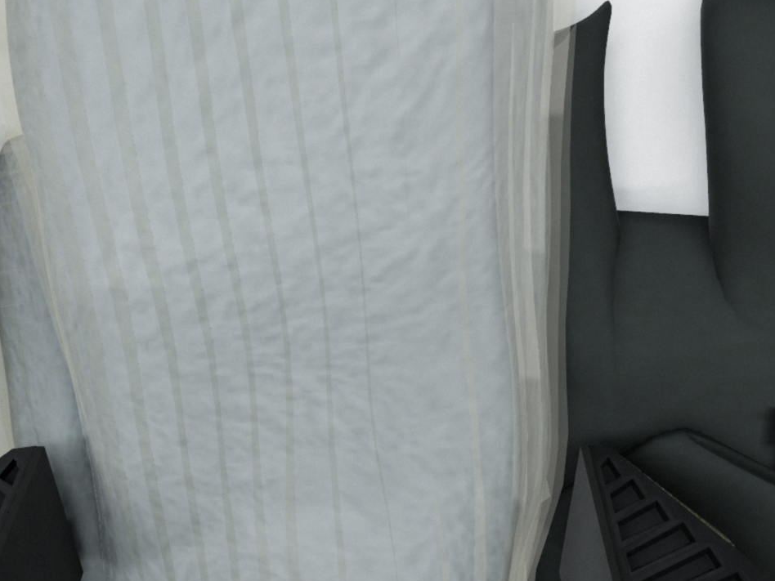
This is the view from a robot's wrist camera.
Do I correct left or right to get aligned with point (683, 249)?
Answer:
For point (683, 249), it's right.
Where is point (44, 13) left-right relative to the gripper fingers, and how far (cm)?
Answer:
3.2 centimeters left, approximately.
By how much, and which way, is point (643, 245) off to the side of the gripper (cm)?
Answer:
4.6 centimeters right, roughly.
how far ahead of the gripper tips is point (44, 13) along its axis
I need it in cm.
Answer:
I'd say 1.2 centimeters.
